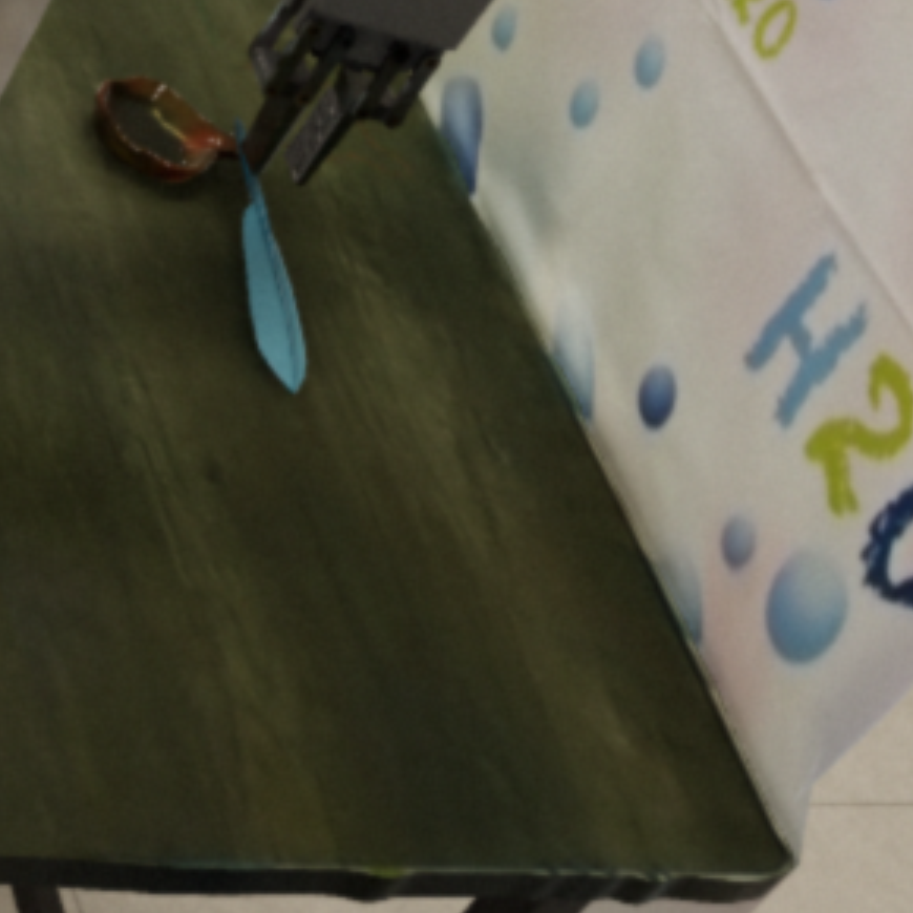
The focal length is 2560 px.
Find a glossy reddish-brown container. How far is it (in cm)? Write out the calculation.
Position in the image: (152, 146)
Edges: (97, 89), (204, 168)
Size in the image = √((204 − 97)² + (168 − 89)²) = 133 px
Real size ≈ 7.3 cm
Depth = focal length × real size ÷ size in the image = 2560 × 7.3 ÷ 133 = 140.5 cm
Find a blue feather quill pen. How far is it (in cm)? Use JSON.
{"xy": [269, 291], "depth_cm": 139.1}
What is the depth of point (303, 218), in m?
1.479
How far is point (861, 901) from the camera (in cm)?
261.2
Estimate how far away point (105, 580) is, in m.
1.186
